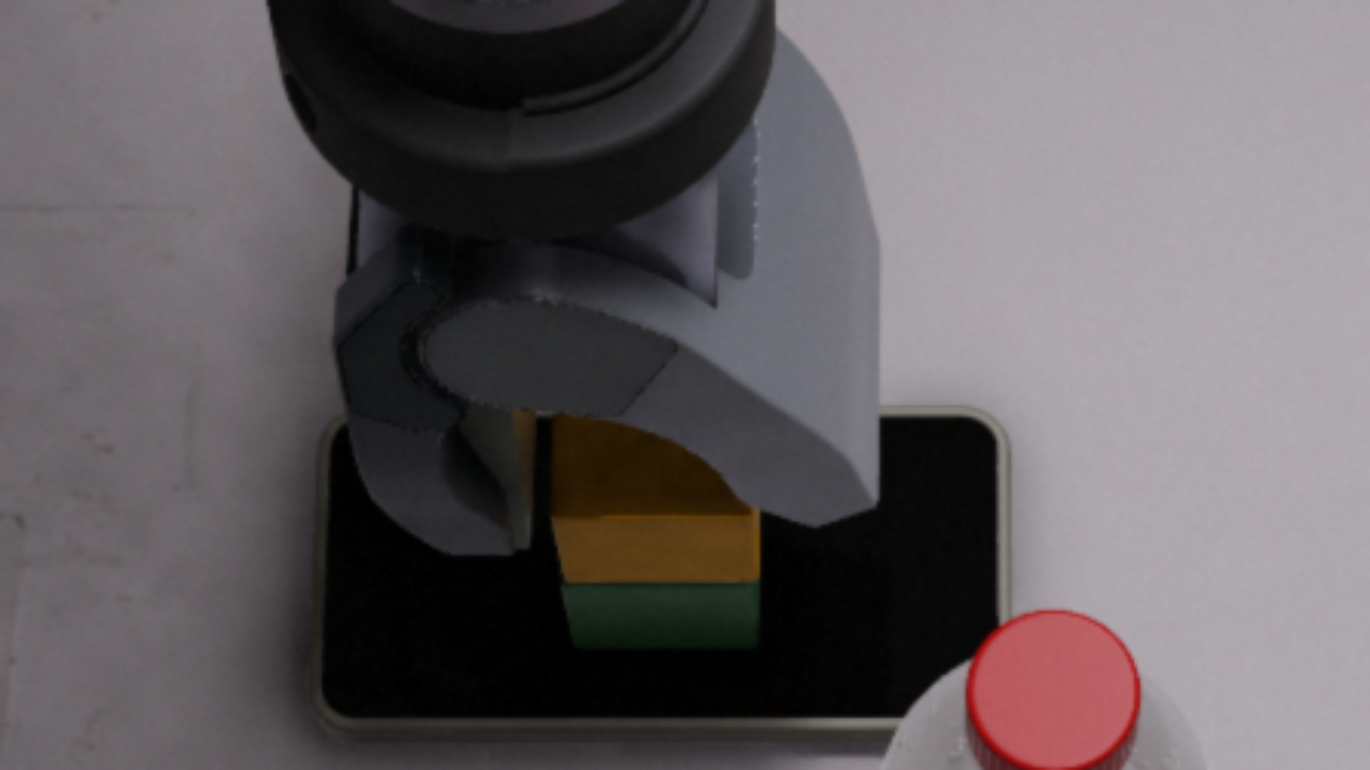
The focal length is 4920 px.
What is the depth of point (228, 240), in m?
1.103
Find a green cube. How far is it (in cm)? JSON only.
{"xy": [639, 615], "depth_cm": 104.2}
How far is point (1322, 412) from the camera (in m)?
1.102
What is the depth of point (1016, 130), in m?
1.120
